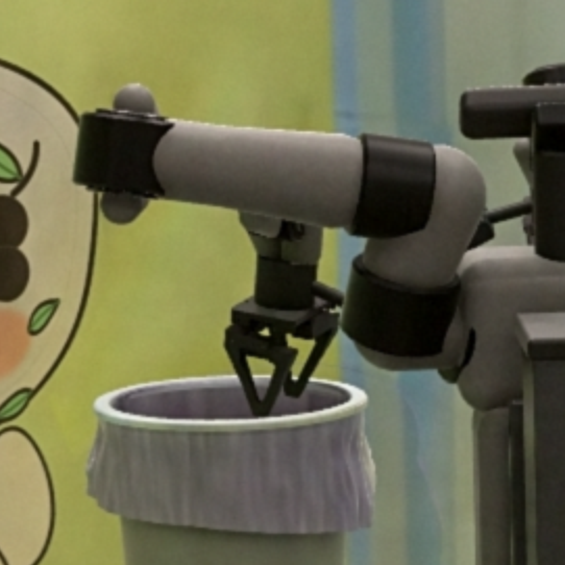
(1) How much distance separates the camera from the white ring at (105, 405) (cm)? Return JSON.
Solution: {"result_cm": 459}
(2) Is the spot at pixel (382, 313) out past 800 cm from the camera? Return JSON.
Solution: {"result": false}
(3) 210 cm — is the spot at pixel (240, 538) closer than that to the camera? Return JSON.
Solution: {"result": false}
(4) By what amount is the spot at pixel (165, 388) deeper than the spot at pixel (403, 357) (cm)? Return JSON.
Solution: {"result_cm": 69}
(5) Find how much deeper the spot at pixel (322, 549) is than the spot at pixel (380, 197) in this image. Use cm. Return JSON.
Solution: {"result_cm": 61}
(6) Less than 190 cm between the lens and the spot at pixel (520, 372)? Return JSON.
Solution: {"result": false}
